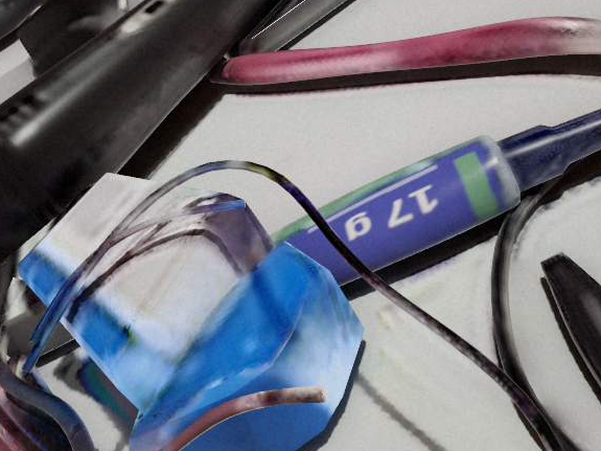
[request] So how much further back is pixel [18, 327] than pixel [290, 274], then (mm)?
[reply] About 43 mm
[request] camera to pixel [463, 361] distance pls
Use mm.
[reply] About 128 mm
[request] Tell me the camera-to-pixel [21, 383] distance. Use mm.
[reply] About 153 mm
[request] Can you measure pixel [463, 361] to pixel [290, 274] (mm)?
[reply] About 35 mm
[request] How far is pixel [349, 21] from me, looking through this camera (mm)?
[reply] About 227 mm
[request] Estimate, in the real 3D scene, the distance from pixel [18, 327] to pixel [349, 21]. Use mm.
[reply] About 136 mm
